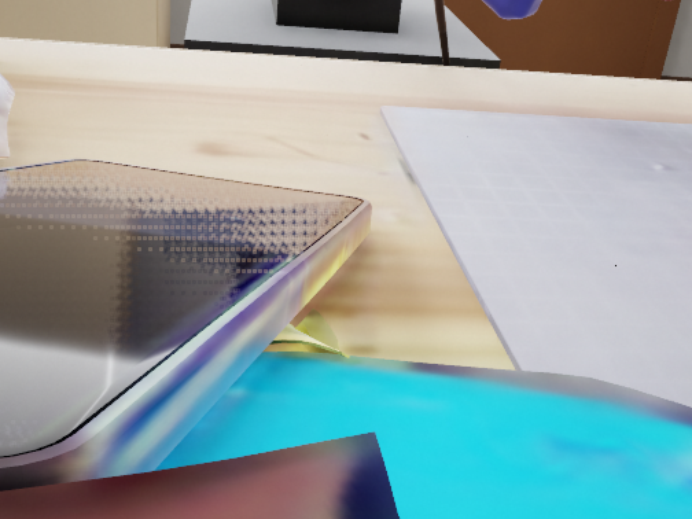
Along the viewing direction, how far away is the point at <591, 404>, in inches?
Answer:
around 4.6 in
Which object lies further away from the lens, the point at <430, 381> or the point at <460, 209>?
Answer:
the point at <460, 209>
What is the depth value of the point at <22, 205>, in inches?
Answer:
around 5.6 in
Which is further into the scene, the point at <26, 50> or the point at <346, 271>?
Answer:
the point at <26, 50>
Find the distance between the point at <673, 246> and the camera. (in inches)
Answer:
around 8.6 in
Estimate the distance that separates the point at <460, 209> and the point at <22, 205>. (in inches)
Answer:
around 4.7 in
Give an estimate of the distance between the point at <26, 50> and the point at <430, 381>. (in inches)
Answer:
around 10.4 in
